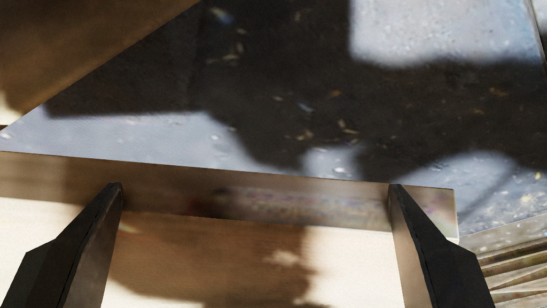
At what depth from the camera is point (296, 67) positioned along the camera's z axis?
35.0 centimetres

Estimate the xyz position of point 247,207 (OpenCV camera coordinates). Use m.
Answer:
(-0.007, 0.014, 0.164)

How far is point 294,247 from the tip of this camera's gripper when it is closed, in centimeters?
2.1

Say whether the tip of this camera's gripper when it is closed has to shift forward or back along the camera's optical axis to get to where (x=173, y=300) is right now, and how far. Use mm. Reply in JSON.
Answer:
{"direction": "forward", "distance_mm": 37}

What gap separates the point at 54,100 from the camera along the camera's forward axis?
1.204 feet

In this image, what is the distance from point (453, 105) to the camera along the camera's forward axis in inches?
14.84

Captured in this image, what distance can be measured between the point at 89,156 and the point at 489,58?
26.2 centimetres

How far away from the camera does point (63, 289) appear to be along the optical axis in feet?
0.400

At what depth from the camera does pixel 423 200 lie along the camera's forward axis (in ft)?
0.542

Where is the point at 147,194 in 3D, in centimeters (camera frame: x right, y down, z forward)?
(-3.5, 1.1, 16.7)

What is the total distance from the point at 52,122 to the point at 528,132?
1.008 feet

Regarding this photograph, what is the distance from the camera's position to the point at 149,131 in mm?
391

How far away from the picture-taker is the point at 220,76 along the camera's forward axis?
1.161ft

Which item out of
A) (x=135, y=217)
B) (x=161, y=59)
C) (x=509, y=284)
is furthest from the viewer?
(x=509, y=284)

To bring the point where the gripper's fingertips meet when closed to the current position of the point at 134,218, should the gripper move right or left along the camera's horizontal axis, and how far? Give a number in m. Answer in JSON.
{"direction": "left", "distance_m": 0.033}

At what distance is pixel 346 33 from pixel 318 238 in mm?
191

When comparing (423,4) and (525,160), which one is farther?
(525,160)

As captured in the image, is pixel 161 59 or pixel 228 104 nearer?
pixel 161 59

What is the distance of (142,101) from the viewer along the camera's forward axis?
369mm

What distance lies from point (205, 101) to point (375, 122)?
108 mm

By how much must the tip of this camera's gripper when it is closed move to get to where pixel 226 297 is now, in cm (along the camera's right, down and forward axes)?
(-1.0, 3.9, 3.0)

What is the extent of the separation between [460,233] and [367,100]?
0.606 ft

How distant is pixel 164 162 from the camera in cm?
41.6

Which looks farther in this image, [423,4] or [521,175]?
[521,175]

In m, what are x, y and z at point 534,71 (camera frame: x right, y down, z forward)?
(0.153, -0.048, 0.356)

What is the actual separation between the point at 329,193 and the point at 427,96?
0.223 meters

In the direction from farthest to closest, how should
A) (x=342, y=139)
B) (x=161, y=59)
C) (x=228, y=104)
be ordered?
(x=342, y=139) → (x=228, y=104) → (x=161, y=59)
